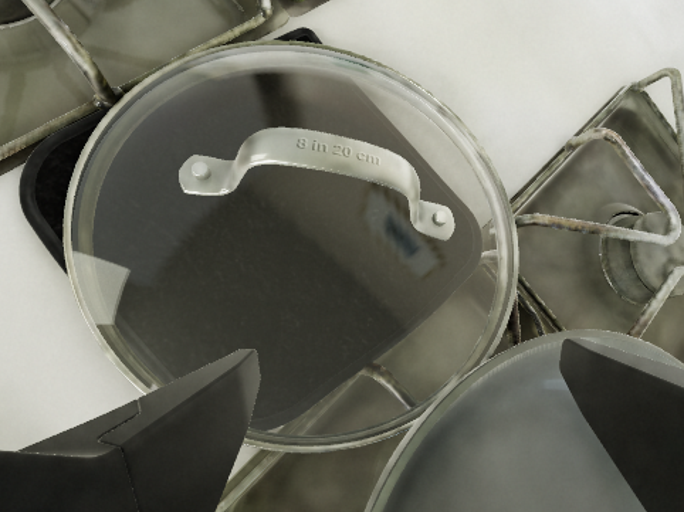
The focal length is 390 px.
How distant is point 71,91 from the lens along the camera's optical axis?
23.0 cm

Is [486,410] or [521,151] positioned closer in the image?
[486,410]

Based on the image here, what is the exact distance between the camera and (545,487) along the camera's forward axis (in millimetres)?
172

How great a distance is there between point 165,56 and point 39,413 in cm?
19.6

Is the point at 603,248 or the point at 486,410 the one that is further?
the point at 603,248

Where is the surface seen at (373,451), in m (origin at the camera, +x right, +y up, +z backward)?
(0.020, -0.115, -0.217)

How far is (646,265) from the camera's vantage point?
25.6 centimetres

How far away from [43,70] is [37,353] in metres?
0.147

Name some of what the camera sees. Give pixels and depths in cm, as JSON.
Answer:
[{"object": "stove grate", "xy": [562, 224], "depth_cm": 21.7}]

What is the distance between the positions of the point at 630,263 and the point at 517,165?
111 millimetres

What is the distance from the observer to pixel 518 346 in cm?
13.5

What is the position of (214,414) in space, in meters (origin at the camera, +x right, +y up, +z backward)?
(-0.026, -0.034, -0.082)

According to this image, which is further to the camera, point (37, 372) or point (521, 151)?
point (521, 151)

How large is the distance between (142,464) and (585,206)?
1.101 feet

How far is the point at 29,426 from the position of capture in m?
0.171

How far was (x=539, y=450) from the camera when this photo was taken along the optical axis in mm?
175

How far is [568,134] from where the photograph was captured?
0.283m

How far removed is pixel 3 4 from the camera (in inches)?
8.59
